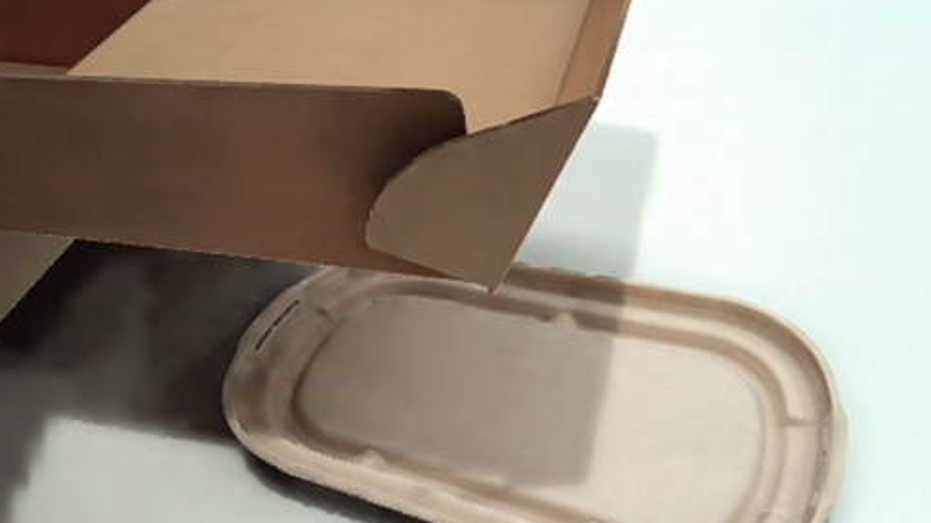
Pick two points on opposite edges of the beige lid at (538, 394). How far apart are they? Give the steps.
Actual span ≈ 20.5 cm
Endpoints: (274, 299), (837, 503)
Span in the image = √((837 - 274)² + (503 - 299)²) = 599 px
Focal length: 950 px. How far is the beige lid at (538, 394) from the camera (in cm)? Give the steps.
Distance from the camera = focal length · actual span / span in the image = 950 · 20.5 / 599 = 32.5 cm
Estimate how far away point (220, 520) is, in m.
0.31
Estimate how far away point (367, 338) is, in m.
0.35
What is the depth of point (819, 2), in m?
0.55
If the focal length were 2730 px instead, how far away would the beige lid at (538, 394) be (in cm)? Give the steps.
Distance from the camera = focal length · actual span / span in the image = 2730 · 20.5 / 599 = 93.4 cm
